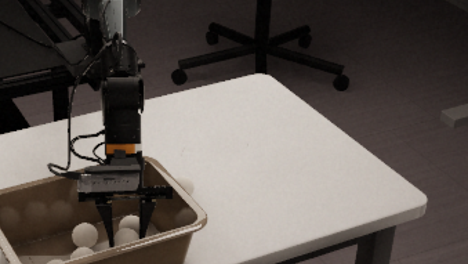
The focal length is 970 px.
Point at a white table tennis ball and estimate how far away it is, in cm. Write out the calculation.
Location: (83, 238)
Edges: (71, 234), (98, 234)
Size in pixels = 98 − 71 = 27 px
Actual size ≈ 4.1 cm
Distance from the camera = focal length × actual size ÷ size in pixels = 970 × 4.1 ÷ 27 = 147.3 cm
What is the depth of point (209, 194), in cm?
167.8
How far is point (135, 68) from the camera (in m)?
1.502
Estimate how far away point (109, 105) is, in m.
1.461
